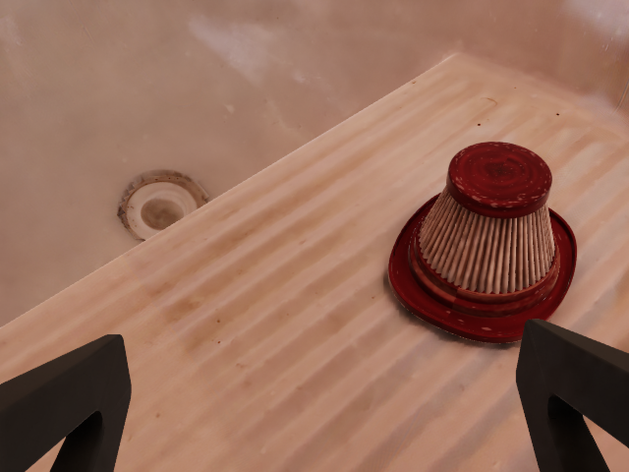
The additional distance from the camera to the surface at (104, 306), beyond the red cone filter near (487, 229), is 0.048 m.
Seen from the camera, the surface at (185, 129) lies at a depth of 0.543 m.
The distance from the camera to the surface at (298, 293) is 0.313 m.
